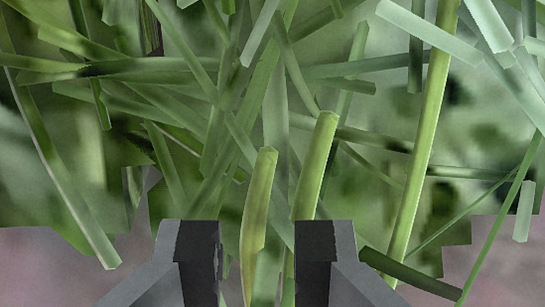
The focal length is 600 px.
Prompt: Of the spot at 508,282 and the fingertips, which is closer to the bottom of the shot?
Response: the spot at 508,282

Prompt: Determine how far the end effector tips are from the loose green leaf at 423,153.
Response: 52 mm

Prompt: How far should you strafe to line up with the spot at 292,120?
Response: 9 mm right

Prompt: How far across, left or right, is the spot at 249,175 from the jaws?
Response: 3 mm left

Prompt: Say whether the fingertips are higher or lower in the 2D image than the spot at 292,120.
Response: lower

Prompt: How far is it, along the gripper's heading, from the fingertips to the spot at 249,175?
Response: 23 mm

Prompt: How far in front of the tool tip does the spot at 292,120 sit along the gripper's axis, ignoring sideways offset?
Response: 28 mm

